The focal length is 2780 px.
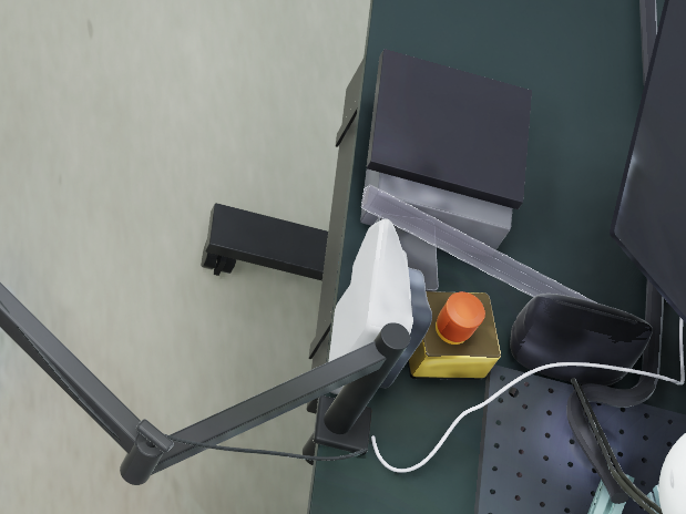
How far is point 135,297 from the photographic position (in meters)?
3.586

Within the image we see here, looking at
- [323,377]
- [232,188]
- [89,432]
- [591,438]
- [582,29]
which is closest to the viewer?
[323,377]

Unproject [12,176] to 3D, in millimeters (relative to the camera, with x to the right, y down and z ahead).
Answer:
(-430, -105, 3619)

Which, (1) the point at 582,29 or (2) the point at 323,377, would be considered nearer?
(2) the point at 323,377

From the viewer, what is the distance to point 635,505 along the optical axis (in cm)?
268.3

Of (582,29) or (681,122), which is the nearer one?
(681,122)

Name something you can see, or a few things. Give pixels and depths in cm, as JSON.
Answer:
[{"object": "translucent strip", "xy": [528, 279], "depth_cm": 275.3}]

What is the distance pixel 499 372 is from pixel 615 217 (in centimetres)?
32.1

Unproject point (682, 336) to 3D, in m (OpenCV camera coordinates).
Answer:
(0.344, 0.080, 2.816)

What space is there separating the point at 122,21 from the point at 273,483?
0.707 m

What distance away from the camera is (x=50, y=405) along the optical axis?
346.6cm

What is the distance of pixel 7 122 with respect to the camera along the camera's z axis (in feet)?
12.003

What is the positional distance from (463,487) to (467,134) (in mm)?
364

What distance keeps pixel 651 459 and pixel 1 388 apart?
40.83 inches

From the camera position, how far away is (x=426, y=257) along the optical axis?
2710mm

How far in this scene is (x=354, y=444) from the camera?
8.603 feet

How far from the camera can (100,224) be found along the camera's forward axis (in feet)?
11.892

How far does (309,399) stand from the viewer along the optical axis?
8.106 ft
